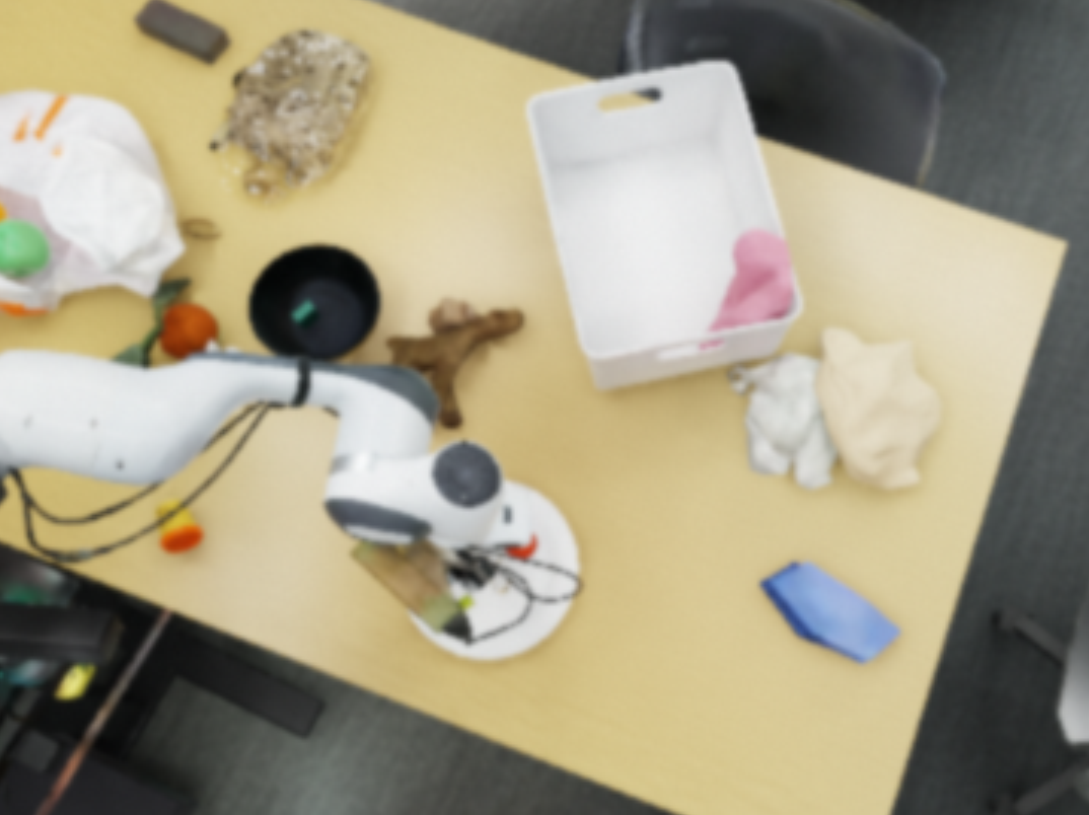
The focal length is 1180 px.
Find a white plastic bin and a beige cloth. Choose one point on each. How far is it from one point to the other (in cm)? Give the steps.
White plastic bin: at (637, 223), depth ≈ 166.3 cm
Beige cloth: at (877, 415), depth ≈ 150.8 cm
Gap in the image plane ≈ 41.5 cm
Depth gap = 166.3 - 150.8 = 15.5 cm
Distance = √(gap in the image plane² + depth gap²) = √(41.5² + 15.5²) = 44.3 cm
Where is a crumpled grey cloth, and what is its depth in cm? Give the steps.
Location: (777, 430)
Edge pixels: (772, 362), (801, 485)
Apparent size = √((801 - 772)² + (485 - 362)²) = 126 px
Physical size ≈ 17.0 cm
Depth = focal length · physical size / apparent size = 1180 · 17.0 / 126 = 159.2 cm
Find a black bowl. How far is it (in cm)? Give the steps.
Location: (314, 281)
Edge pixels: (249, 302), (380, 302)
Apparent size = 380 - 249 = 131 px
Physical size ≈ 16.8 cm
Depth = focal length · physical size / apparent size = 1180 · 16.8 / 131 = 151.3 cm
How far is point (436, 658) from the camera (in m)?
1.469
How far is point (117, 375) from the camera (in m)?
1.083
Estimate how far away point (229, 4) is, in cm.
175.4
